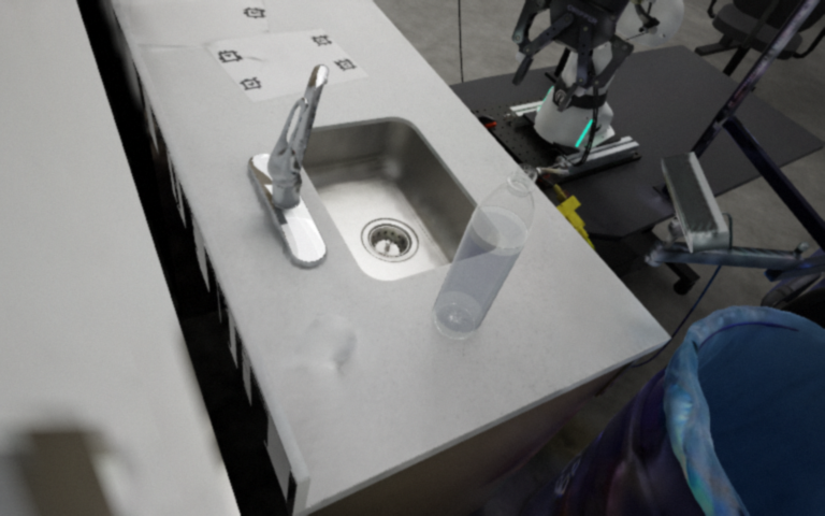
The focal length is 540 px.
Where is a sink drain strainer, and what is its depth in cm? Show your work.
Position in the image: (392, 233)
Endpoints: (369, 241), (409, 241)
Size in the image = 409 - 369 = 40 px
True size ≈ 8.2 cm
Depth = focal length * true size / size in the image = 540 * 8.2 / 40 = 110.7 cm
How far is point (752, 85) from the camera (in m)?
1.118
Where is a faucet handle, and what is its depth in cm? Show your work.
Position in the image: (280, 159)
Endpoints: (283, 187), (289, 112)
Size in the image = sqrt((289 - 283)^2 + (187 - 112)^2) = 75 px
True size ≈ 11.0 cm
Depth = focal length * true size / size in the image = 540 * 11.0 / 75 = 79.2 cm
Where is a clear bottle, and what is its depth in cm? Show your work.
Position in the image: (474, 285)
Endpoints: (462, 237), (514, 264)
Size in the image = sqrt((514 - 462)^2 + (264 - 237)^2) = 59 px
True size ≈ 7.1 cm
Depth = focal length * true size / size in the image = 540 * 7.1 / 59 = 65.0 cm
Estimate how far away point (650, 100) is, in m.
1.692
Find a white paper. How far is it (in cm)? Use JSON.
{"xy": [287, 54], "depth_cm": 116.2}
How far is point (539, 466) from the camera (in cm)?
159.7
